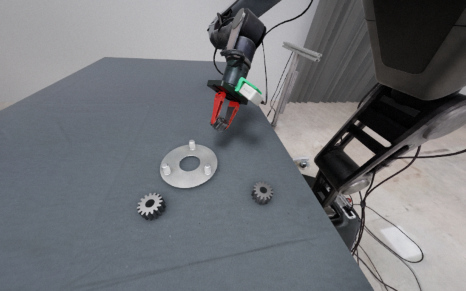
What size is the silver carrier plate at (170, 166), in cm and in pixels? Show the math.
True size: about 13.6 cm
Edges: (163, 180), (214, 152)
Apparent size = sqrt((214 - 163)^2 + (180 - 152)^2) = 58 px
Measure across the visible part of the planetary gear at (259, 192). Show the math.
True size: about 4.1 cm
Edges: (252, 190), (272, 196)
Apparent size = sqrt((272 - 252)^2 + (196 - 190)^2) = 21 px
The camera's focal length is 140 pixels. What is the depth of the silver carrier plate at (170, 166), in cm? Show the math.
Depth = focal length * true size / apparent size = 140 * 13.6 / 58 = 32.8 cm
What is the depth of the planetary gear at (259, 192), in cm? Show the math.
Depth = focal length * true size / apparent size = 140 * 4.1 / 21 = 27.3 cm
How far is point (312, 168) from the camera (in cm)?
155.9
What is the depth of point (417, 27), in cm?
24.3
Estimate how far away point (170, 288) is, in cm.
19.8
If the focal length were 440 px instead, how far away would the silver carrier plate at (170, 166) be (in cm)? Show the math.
Depth = focal length * true size / apparent size = 440 * 13.6 / 58 = 103.2 cm
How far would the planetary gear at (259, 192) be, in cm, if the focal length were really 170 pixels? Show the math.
Depth = focal length * true size / apparent size = 170 * 4.1 / 21 = 33.2 cm
